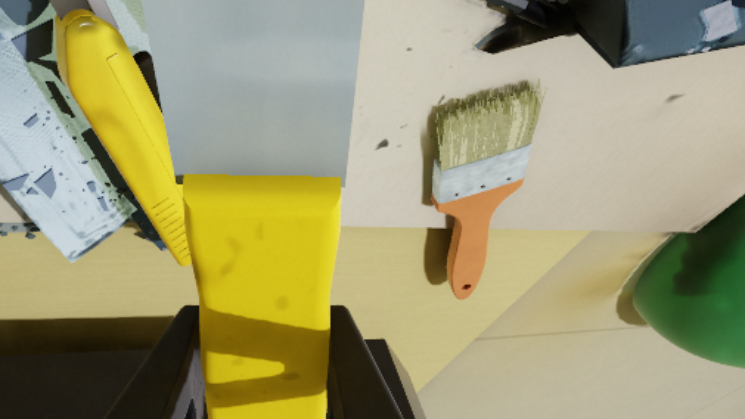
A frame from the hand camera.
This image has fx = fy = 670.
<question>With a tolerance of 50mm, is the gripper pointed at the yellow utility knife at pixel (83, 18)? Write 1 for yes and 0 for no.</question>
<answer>0</answer>
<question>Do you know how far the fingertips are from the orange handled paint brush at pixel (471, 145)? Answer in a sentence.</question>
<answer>The orange handled paint brush is located 257mm from the end effector's fingertips.</answer>
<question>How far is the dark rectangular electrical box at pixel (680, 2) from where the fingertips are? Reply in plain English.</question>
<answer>Straight-line range from the fingertips to the dark rectangular electrical box: 230mm.</answer>
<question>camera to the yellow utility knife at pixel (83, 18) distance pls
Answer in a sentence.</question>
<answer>The z-distance from the camera to the yellow utility knife at pixel (83, 18) is 222mm.</answer>
